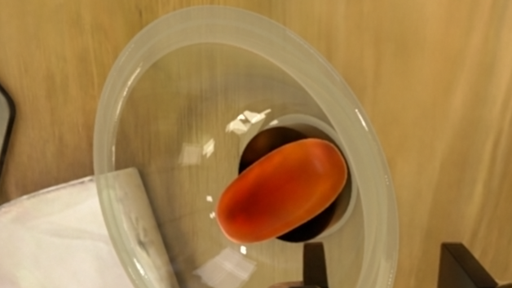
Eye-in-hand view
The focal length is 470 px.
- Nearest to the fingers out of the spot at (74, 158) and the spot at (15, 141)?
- The spot at (74, 158)
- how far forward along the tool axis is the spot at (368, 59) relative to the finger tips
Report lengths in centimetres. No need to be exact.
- 9 centimetres
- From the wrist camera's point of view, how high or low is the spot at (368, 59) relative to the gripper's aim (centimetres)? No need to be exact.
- Up: 7 centimetres
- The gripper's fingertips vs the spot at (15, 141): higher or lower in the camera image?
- Lower
